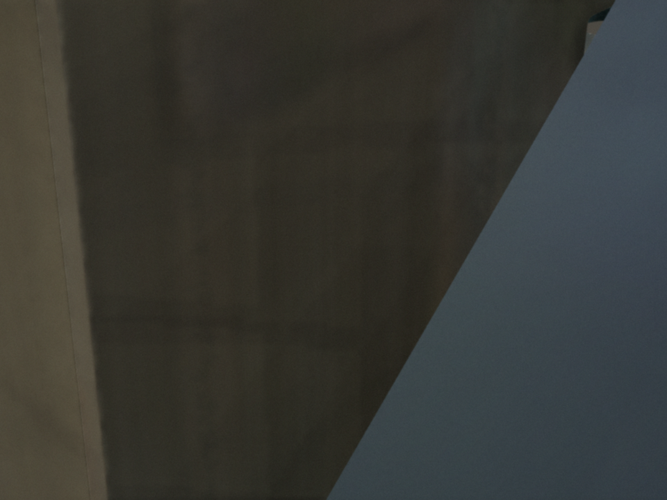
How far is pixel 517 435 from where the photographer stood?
23.2cm

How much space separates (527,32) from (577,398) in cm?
18.7

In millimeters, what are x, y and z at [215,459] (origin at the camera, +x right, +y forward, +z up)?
(-28, 418, -49)

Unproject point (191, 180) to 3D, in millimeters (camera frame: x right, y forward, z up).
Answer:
(-29, 364, 14)

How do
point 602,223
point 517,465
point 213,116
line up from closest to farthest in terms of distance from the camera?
point 517,465
point 602,223
point 213,116

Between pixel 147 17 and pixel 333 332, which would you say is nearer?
pixel 147 17

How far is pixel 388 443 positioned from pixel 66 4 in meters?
0.125

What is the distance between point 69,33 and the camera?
324 mm

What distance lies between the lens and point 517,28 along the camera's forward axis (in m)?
0.407

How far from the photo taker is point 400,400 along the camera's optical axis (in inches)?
9.34

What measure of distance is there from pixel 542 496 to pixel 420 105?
0.186 metres

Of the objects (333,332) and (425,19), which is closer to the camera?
(425,19)

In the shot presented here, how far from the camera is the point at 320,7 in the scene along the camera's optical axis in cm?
36.2

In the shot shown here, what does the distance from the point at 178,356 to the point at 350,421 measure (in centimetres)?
7.0

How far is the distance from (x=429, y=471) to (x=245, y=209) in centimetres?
15.9

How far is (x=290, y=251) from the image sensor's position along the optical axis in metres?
0.396

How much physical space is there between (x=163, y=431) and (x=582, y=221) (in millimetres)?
160

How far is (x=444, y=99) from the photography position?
403 millimetres

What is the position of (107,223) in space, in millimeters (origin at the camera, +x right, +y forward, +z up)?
(-45, 355, 5)

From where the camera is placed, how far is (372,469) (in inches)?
8.96

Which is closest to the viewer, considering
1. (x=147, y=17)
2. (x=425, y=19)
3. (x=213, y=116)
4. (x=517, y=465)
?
(x=517, y=465)

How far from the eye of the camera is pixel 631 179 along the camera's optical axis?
0.899 ft

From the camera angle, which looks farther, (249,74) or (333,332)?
(333,332)
